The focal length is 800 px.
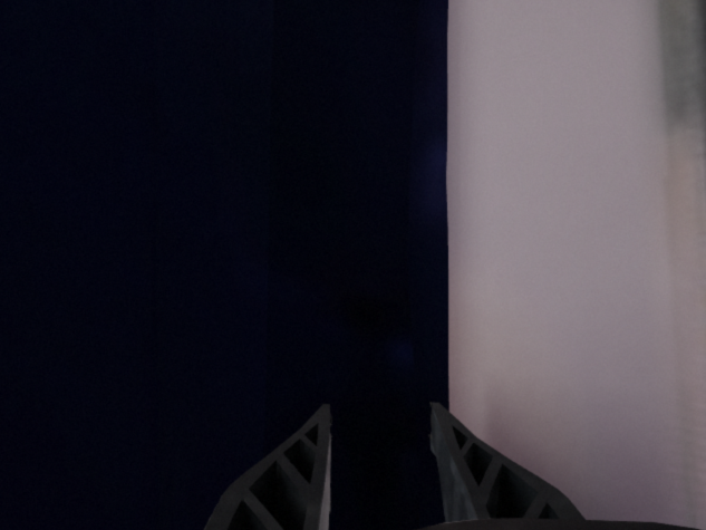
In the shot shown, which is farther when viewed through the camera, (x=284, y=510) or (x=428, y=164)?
(x=428, y=164)

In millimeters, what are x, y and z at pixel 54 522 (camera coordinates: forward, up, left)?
(224, -73, 84)

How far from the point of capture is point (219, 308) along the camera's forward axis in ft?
0.59

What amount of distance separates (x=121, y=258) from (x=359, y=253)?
72mm

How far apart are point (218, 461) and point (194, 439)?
0.01 meters

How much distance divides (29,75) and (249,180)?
85 millimetres

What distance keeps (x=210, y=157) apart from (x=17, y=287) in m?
0.08

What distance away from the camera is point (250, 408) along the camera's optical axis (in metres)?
0.17

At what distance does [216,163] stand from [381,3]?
1.94 inches

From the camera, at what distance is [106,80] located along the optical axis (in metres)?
0.20

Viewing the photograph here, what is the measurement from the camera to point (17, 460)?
227 millimetres

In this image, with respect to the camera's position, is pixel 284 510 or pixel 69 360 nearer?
pixel 284 510

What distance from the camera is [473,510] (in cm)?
12.4

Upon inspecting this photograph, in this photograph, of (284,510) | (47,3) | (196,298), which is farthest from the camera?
(47,3)

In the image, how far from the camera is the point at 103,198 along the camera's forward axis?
0.21 metres

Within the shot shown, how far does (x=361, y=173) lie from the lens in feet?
0.55

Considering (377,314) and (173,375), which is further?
(173,375)

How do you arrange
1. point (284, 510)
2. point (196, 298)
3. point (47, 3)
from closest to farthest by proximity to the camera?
1. point (284, 510)
2. point (196, 298)
3. point (47, 3)

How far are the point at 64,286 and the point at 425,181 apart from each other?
0.10 m

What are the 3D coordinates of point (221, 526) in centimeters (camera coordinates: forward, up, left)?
(11.9, -3.9, 2.0)

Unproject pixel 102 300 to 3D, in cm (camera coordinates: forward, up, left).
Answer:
(21.0, -0.9, 6.6)

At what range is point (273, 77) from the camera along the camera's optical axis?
161 mm

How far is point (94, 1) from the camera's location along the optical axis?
0.20 meters
